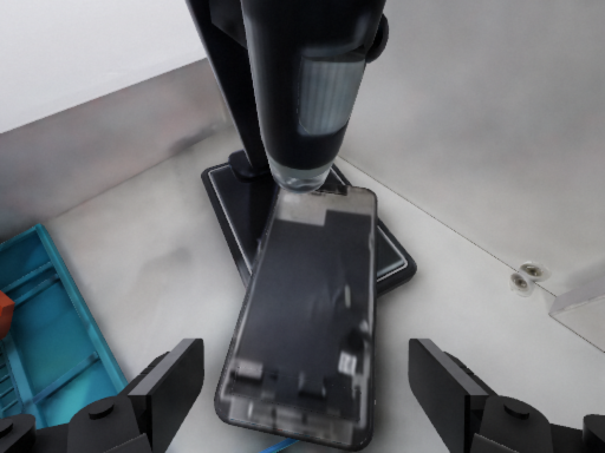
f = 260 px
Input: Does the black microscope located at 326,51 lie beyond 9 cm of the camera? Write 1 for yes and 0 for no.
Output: 0
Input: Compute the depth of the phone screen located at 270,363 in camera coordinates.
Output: 12.1 cm
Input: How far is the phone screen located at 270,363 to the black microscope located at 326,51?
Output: 12.2 cm
